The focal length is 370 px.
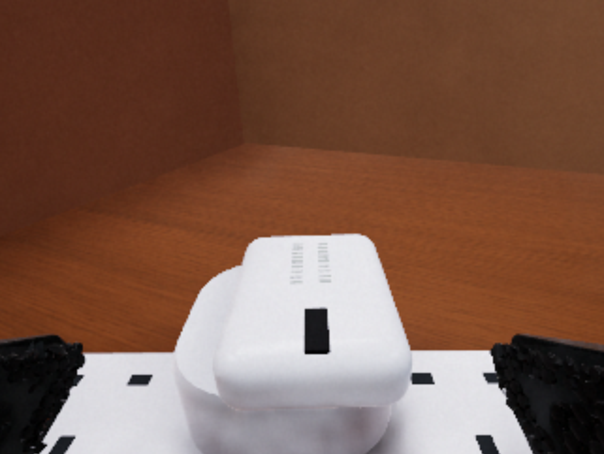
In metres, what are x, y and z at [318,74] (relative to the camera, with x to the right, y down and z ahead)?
(0.022, -0.184, 0.451)

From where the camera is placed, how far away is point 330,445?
0.079 metres

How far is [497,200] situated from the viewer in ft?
1.003

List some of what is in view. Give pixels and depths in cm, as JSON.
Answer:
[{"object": "charger", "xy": [298, 385], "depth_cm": 6.8}]

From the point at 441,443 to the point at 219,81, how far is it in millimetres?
469

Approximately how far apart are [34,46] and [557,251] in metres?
0.395

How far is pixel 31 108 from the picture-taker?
28.8cm

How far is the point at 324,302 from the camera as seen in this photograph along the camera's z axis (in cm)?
8.1

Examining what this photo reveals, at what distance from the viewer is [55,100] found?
30.3cm

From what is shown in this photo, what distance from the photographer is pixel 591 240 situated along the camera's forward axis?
23.7cm

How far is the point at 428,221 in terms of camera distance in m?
0.274

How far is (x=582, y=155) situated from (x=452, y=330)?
0.306m

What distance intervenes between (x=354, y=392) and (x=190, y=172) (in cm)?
38.4

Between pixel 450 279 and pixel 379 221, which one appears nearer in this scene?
pixel 450 279

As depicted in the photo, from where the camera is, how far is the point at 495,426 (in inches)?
3.64

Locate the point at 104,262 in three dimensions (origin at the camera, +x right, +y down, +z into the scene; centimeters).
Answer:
(-12.6, 2.3, 23.8)

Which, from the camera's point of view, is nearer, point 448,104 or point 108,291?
point 108,291
